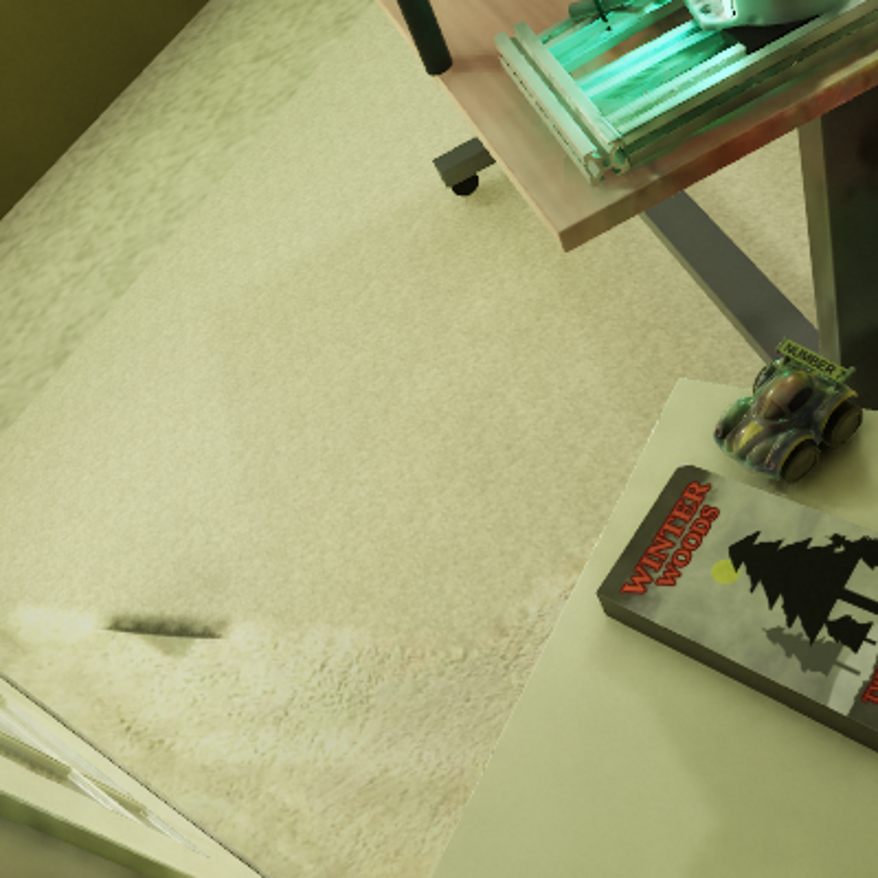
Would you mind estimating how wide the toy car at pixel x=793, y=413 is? 8.4cm.
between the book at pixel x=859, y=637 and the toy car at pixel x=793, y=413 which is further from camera The toy car.
